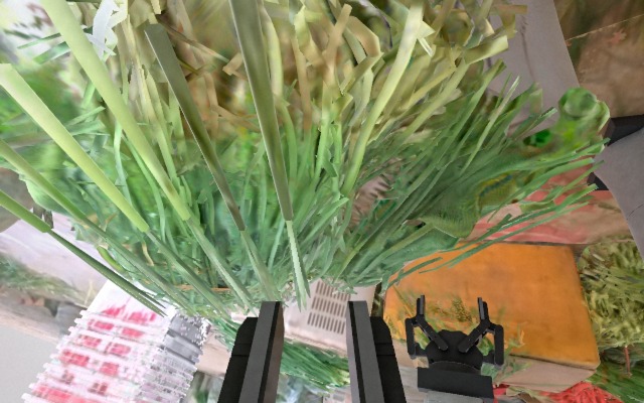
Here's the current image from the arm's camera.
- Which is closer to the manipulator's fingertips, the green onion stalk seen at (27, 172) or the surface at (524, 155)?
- Should be the green onion stalk seen at (27, 172).
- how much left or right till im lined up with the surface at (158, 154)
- From here, 0.09 m left.
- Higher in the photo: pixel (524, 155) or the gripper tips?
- Pixel (524, 155) is higher in the photo.
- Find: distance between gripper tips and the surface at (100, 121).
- Estimated at 0.13 m.
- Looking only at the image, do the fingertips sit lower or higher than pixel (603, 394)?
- In the image, the fingertips appear higher than pixel (603, 394).
